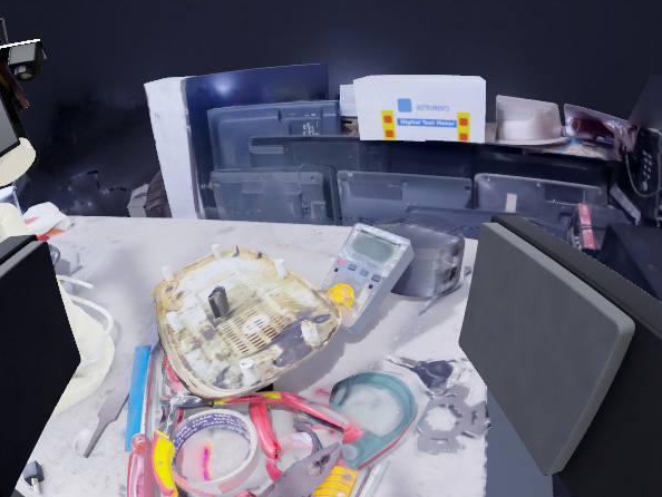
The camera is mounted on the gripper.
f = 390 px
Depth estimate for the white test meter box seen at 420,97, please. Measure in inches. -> 56.5
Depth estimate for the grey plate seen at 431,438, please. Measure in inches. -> 14.4
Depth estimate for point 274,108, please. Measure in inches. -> 69.6
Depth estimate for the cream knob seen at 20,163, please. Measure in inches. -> 8.1
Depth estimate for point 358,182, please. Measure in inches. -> 60.2
